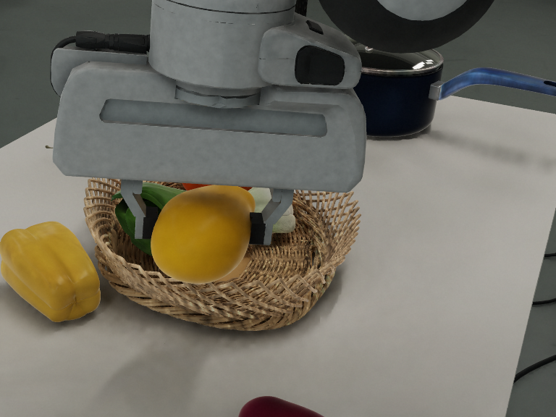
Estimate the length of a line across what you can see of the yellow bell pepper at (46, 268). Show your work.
Physical size ≈ 9.1 cm
Endpoints: (21, 228), (78, 318)
Size in pixels = √((78 - 21)² + (318 - 228)²) = 107 px
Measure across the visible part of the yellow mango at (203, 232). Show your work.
Physical size ≈ 6.2 cm
Endpoints: (155, 224), (248, 241)
Size in pixels = √((248 - 155)² + (241 - 224)²) = 95 px
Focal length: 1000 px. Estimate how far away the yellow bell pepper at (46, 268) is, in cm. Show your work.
Distance from the camera = focal length × physical size / size in pixels = 1000 × 9.1 / 107 = 85.0 cm
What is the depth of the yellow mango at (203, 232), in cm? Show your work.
Distance from the camera = focal length × physical size / size in pixels = 1000 × 6.2 / 95 = 65.3 cm
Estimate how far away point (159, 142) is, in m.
0.63
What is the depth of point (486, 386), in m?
0.76
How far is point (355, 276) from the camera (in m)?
0.90
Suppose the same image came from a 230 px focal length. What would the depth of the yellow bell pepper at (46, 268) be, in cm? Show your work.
Distance from the camera = focal length × physical size / size in pixels = 230 × 9.1 / 107 = 19.6 cm
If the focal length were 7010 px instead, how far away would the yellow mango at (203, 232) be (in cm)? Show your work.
Distance from the camera = focal length × physical size / size in pixels = 7010 × 6.2 / 95 = 457.5 cm
